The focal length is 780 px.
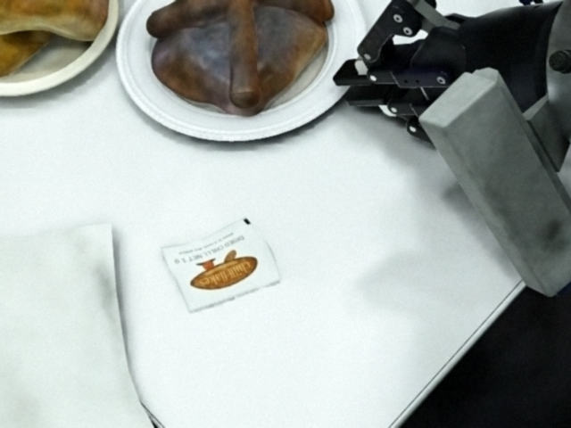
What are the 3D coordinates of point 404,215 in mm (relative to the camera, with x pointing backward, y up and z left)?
(-520, -1, -79)

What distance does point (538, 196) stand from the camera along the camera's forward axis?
0.394 metres

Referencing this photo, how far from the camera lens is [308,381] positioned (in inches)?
18.41

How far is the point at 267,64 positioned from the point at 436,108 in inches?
8.42

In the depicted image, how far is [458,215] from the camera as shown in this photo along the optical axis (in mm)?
518

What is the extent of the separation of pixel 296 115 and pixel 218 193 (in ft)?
0.258

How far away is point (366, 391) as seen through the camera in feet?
1.518

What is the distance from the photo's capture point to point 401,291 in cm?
49.3

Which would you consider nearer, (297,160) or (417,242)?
(417,242)

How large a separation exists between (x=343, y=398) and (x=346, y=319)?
0.163ft

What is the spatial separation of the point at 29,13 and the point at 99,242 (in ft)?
0.569

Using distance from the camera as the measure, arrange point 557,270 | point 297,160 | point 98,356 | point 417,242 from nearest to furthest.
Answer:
point 557,270 → point 98,356 → point 417,242 → point 297,160

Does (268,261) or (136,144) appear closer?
(268,261)

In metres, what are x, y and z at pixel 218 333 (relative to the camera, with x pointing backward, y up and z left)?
(-0.486, -0.075, 0.042)

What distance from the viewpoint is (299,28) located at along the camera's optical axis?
573 millimetres

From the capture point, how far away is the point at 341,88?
1.835 ft

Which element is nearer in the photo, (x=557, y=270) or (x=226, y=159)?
(x=557, y=270)

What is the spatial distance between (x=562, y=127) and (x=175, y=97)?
283mm

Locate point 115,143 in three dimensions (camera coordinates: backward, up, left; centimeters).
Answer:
(-56.2, 5.1, 12.3)

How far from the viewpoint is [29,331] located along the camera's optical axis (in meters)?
0.490

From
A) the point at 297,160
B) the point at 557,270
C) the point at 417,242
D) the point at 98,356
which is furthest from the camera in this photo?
the point at 297,160

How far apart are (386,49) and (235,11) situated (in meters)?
0.122

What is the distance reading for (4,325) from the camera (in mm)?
493
